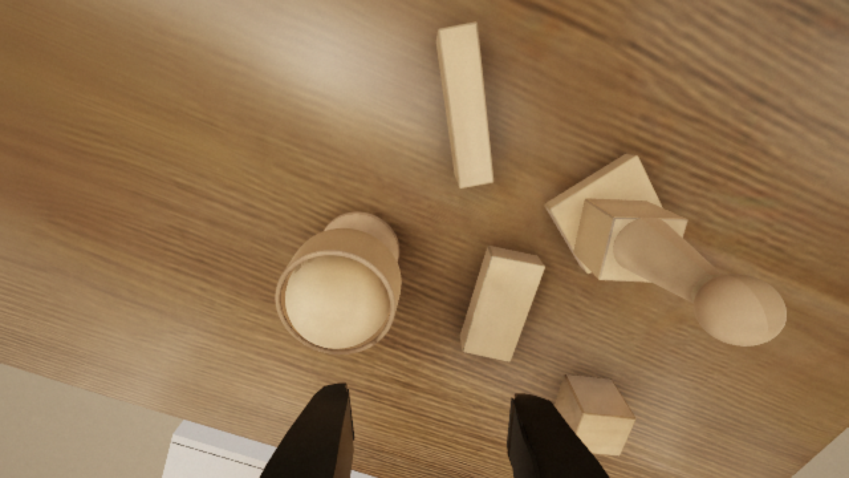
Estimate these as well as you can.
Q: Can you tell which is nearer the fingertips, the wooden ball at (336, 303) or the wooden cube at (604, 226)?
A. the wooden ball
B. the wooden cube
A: A
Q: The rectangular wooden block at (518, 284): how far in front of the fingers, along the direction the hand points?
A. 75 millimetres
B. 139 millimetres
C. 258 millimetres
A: A
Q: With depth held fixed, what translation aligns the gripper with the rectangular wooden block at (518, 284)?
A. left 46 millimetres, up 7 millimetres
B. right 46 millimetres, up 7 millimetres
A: B
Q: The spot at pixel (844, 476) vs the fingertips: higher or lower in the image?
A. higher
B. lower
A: B
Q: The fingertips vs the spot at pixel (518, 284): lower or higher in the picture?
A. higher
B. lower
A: B
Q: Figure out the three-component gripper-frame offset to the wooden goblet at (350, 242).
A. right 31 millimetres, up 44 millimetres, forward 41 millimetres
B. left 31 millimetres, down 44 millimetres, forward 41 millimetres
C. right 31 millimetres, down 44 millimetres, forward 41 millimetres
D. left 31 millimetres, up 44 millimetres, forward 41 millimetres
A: D
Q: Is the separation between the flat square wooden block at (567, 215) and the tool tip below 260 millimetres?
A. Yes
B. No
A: A
